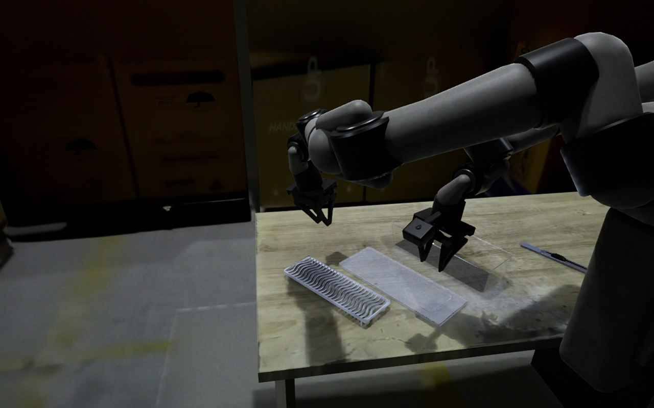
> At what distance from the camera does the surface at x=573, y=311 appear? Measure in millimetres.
roughly 666 millimeters
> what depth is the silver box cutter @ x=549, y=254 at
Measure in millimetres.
roughly 1099 millimeters
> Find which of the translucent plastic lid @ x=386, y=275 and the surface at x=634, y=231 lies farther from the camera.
the translucent plastic lid @ x=386, y=275
